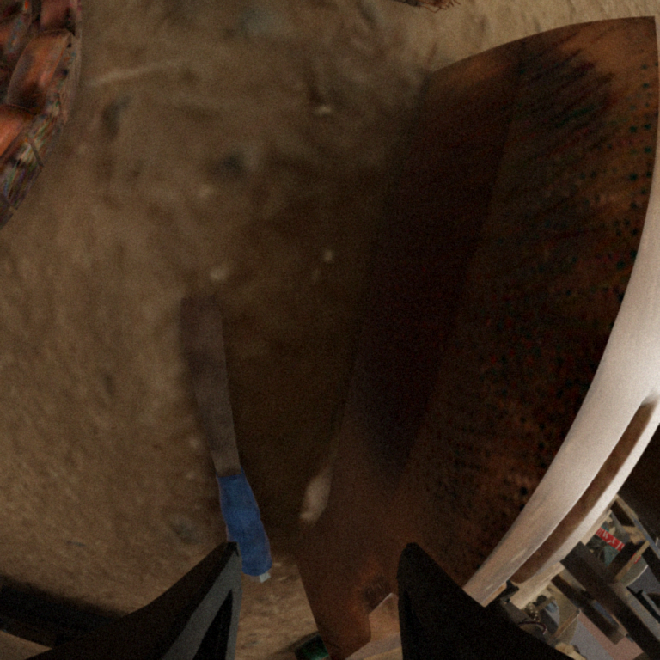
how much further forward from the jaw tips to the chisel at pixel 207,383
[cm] 7.6 centimetres
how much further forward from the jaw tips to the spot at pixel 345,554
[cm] 8.2 centimetres
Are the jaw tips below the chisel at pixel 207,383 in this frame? Yes
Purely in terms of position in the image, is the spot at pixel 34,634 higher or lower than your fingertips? Lower
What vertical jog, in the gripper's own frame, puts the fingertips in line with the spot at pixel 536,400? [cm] Up: 4.8 centimetres
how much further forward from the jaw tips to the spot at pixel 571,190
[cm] 1.3 centimetres
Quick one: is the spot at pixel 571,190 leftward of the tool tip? No
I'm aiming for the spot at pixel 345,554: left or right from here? Right
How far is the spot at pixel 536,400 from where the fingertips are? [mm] 76 millimetres
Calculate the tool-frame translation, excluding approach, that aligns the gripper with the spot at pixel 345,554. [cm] Right: 1.3 centimetres, down: 9.9 centimetres
